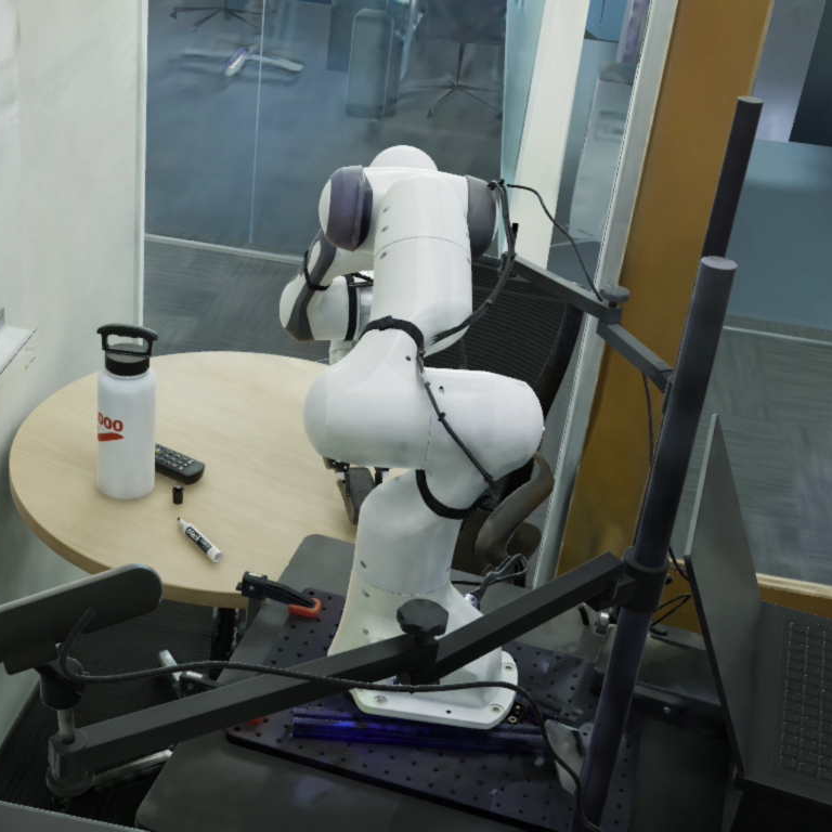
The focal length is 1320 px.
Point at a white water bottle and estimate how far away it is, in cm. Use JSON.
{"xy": [127, 454], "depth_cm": 203.6}
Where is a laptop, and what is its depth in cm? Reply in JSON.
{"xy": [796, 668], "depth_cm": 149.8}
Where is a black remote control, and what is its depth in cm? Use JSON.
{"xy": [177, 467], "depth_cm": 213.2}
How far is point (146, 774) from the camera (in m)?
2.428
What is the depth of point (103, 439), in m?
2.037
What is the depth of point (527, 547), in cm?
249.6
